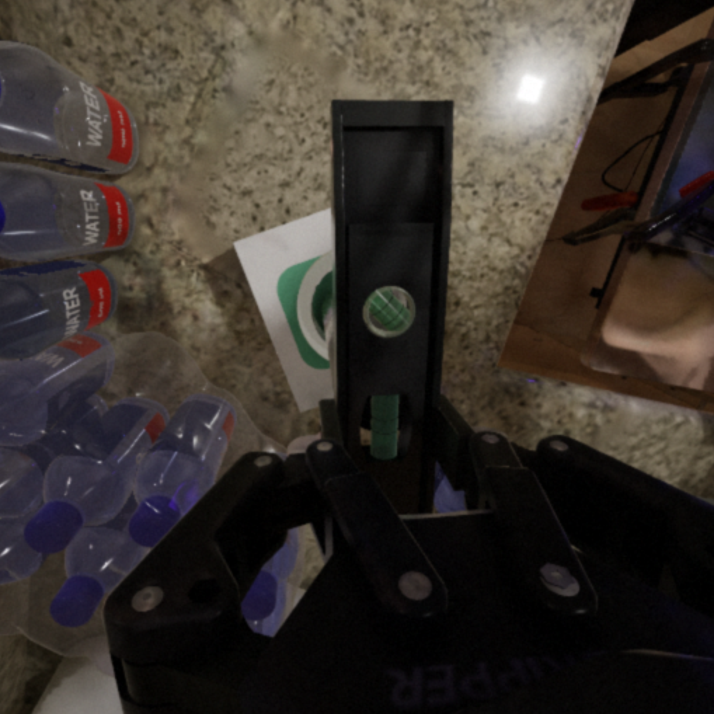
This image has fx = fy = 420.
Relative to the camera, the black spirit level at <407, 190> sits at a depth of 14.0 centimeters.
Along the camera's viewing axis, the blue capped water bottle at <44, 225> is 24.9 centimeters out.
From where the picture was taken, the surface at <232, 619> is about 7.5 centimeters away.
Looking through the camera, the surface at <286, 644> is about 7.0 centimeters away.
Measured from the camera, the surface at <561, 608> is 7.2 centimeters away.
